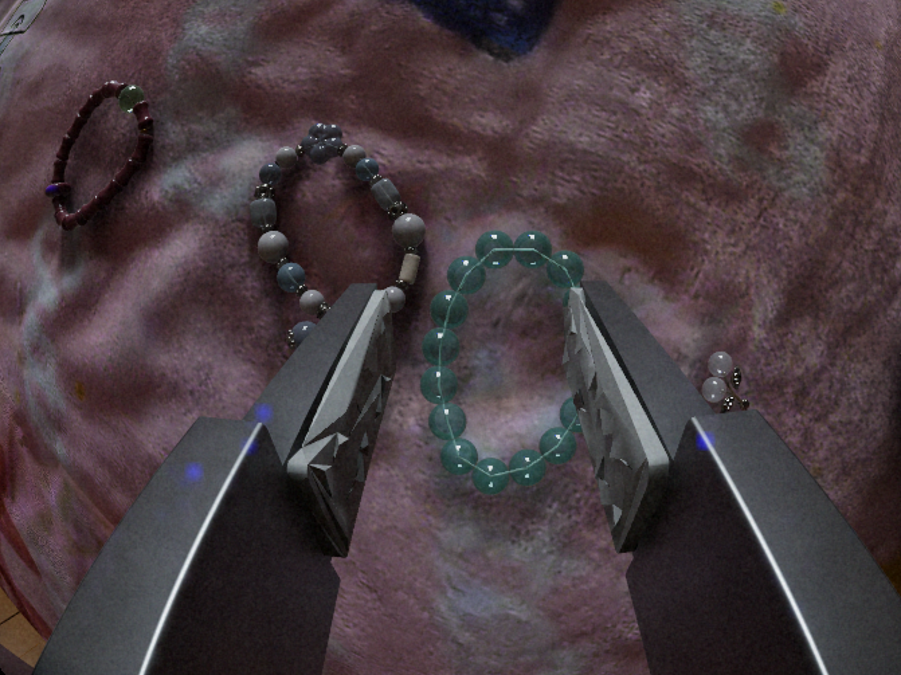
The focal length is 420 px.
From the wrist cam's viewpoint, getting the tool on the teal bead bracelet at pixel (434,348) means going down.
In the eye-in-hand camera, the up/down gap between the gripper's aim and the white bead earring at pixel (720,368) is three centimetres down.
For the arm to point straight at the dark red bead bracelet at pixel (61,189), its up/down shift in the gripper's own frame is three centimetres up.
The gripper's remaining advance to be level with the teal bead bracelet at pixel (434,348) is four centimetres.
